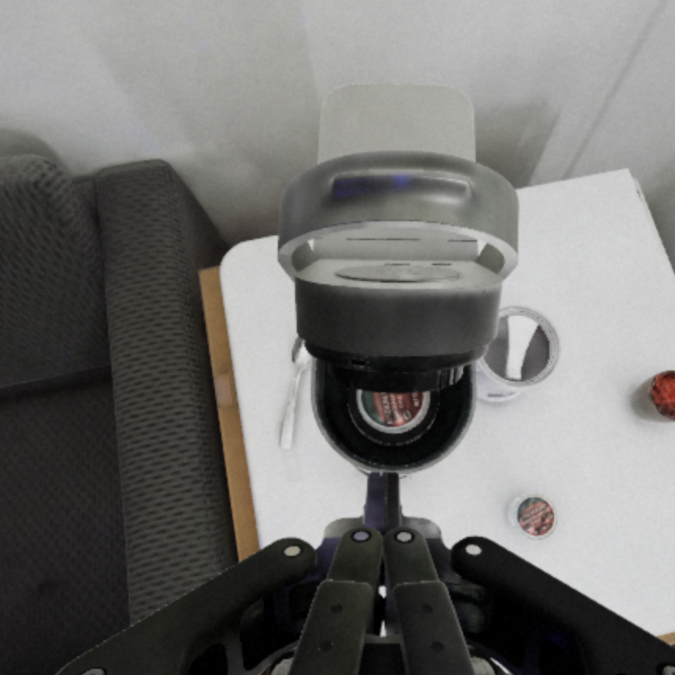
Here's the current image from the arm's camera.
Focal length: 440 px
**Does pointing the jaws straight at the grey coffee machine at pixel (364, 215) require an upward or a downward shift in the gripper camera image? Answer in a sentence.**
Go up.

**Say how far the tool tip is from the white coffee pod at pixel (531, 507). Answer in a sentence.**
It's 376 mm.

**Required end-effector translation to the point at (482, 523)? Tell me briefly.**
Roughly 119 mm right, 226 mm down and 312 mm forward.

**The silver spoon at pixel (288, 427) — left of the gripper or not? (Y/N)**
Y.

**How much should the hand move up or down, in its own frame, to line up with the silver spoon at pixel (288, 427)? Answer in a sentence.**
In gripper coordinates, the vertical correction needed to align with the silver spoon at pixel (288, 427) is 122 mm down.

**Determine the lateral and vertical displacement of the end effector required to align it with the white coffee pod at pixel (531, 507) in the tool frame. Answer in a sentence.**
The sideways and vertical offset from the gripper's axis to the white coffee pod at pixel (531, 507) is 165 mm right and 186 mm down.

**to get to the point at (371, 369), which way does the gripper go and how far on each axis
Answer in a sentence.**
It's 5 mm left, 41 mm up and 31 mm forward.

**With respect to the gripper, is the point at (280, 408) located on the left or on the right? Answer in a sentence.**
That's left.

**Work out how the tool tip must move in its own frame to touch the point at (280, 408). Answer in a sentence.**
Measured from the fingertips in the gripper's frame, the point at (280, 408) lies 133 mm left, 104 mm down and 381 mm forward.

